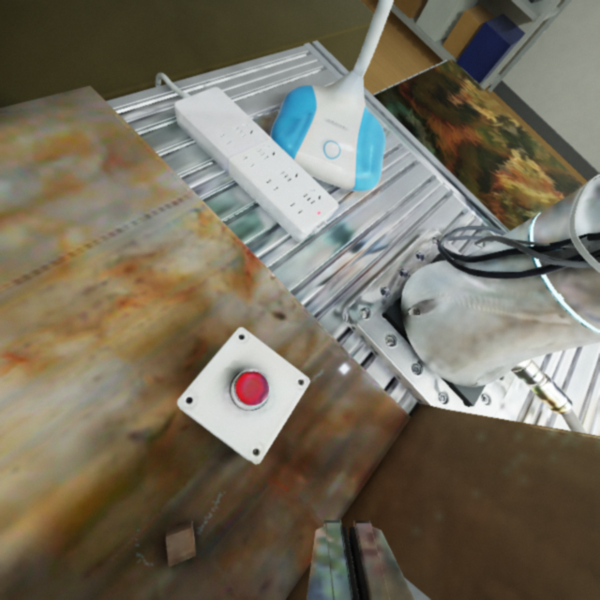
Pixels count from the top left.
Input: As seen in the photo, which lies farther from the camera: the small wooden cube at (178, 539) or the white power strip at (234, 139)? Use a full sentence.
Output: For the small wooden cube at (178, 539) versus the white power strip at (234, 139), the deeper object is the white power strip.
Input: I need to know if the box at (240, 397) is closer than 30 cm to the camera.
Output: yes
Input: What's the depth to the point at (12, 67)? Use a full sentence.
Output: The point at (12, 67) lies at roughly 41.0 cm from the camera.
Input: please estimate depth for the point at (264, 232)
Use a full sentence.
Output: The distance between the lens and the point at (264, 232) is 40.2 cm.
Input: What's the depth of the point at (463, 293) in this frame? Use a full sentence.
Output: The range from the camera to the point at (463, 293) is 31.3 cm.
